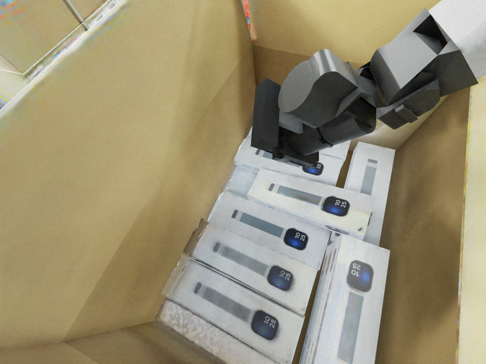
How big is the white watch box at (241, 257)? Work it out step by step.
Physical span: about 24.6 cm
Edge pixels: (192, 233), (311, 292)
Apparent span = sqrt((311 - 192)^2 + (292 - 233)^2) = 133 px
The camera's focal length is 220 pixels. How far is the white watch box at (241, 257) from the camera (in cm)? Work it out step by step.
Depth = focal length * physical span / apparent span = 220 * 24.6 / 133 = 40.7 cm
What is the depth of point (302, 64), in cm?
23.6
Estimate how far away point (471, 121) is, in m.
0.278
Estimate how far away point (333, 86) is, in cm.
21.9
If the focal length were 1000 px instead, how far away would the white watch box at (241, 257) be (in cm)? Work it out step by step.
Depth = focal length * physical span / apparent span = 1000 * 24.6 / 133 = 185.0 cm
